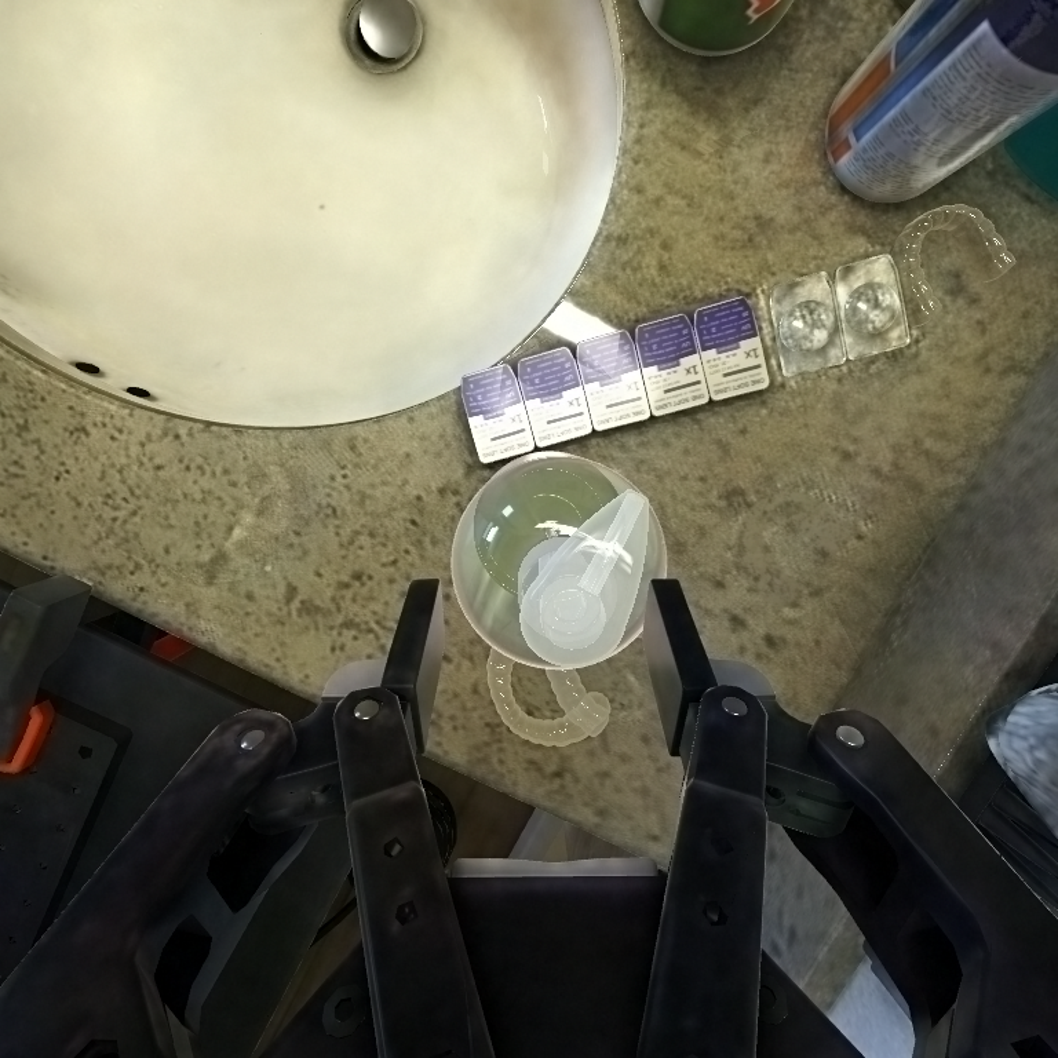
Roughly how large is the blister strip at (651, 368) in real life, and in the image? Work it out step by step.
Physical span ≈ 14.7 cm
Edges: (468, 418), (760, 340)
Span in the image = √((760 − 468)² + (418 − 340)²) = 302 px
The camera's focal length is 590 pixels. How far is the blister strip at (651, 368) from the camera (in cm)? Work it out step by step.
Distance from the camera = focal length × physical span ÷ span in the image = 590 × 14.7 ÷ 302 = 28.7 cm
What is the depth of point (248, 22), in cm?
40.7
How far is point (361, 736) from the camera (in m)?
0.101
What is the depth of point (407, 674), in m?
0.117
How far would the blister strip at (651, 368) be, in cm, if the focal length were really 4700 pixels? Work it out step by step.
Distance from the camera = focal length × physical span ÷ span in the image = 4700 × 14.7 ÷ 302 = 228.8 cm
